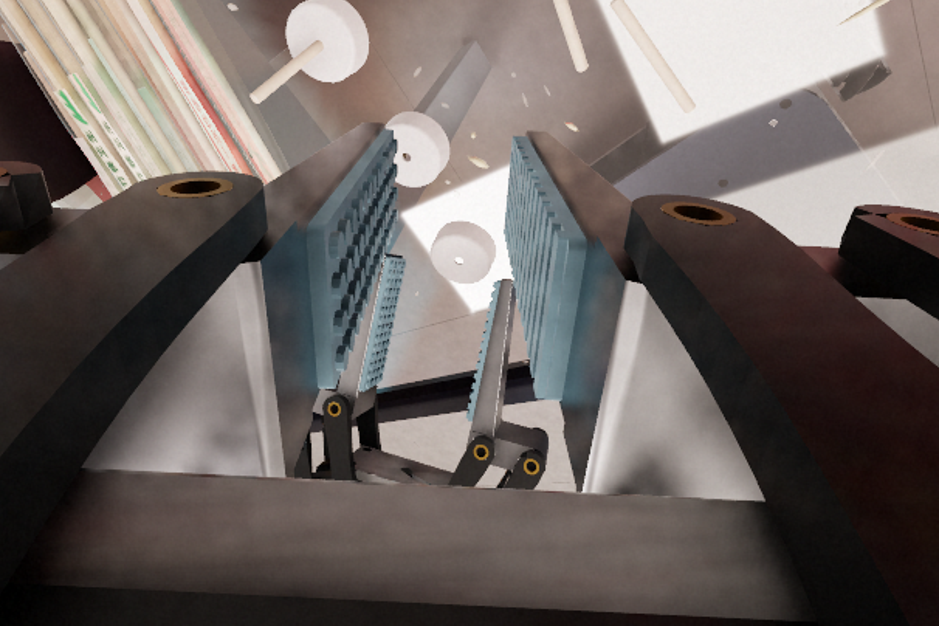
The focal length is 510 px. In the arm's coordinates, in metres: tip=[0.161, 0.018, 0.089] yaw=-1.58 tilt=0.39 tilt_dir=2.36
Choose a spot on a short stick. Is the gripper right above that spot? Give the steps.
Short stick: pixel (673, 82)
Going straight down, the gripper lands at: (535, 50)
Error right in the picture ≈ 0.048 m
Error up in the picture ≈ -0.003 m
Picture right, in the arm's axes = (cos(yaw), sin(yaw)) = (cos(-1.58), sin(-1.58)) = (-0.009, -1.000)
Picture up, in the arm's axes = (-sin(yaw), cos(yaw)) = (1.000, -0.009)
Move = error right × picture right + error up × picture up = 0.048 × (-0.009, -1.000) + (-0.003) × (1.000, -0.009) = (-0.003, -0.048) m
Target = tip + move = (0.161, 0.018) + (-0.003, -0.048) = (0.158, -0.030) m
Distance to move = √((-0.003)² + (-0.048)²) = 0.048 m
Lined up (within 0.02 m)? 0.048 ≥ 0.02, so no
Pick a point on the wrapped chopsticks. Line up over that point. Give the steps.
Wrapped chopsticks: pixel (104, 67)
Going straight down, the gripper lands at: (535, 50)
Error right in the picture ≈ -0.187 m
Error up in the picture ≈ -0.028 m
Picture right, in the arm's axes = (cos(yaw), sin(yaw)) = (cos(-1.58), sin(-1.58)) = (-0.009, -1.000)
Picture up, in the arm's axes = (-sin(yaw), cos(yaw)) = (1.000, -0.009)
Move = error right × picture right + error up × picture up = -0.187 × (-0.009, -1.000) + (-0.028) × (1.000, -0.009) = (-0.026, 0.187) m
Target = tip + move = (0.161, 0.018) + (-0.026, 0.187) = (0.135, 0.205) m
Distance to move = √((-0.026)² + 0.187²) = 0.189 m
Already lined up (within 0.02 m)? 0.189 ≥ 0.02, so no
